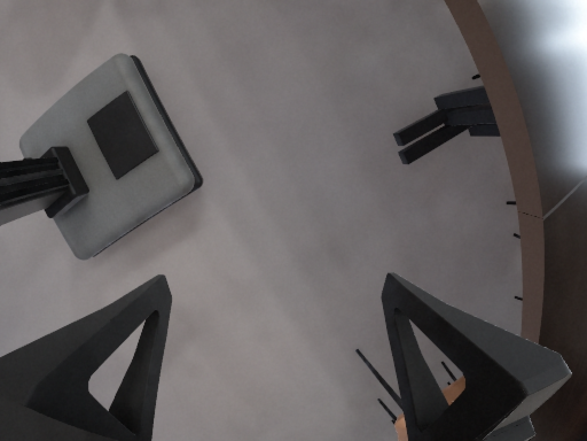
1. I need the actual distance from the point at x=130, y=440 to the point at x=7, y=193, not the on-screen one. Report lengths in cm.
58.4 centimetres
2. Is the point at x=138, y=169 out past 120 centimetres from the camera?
no
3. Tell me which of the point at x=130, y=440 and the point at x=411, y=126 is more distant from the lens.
the point at x=411, y=126
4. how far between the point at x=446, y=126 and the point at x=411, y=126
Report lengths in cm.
17.0 centimetres
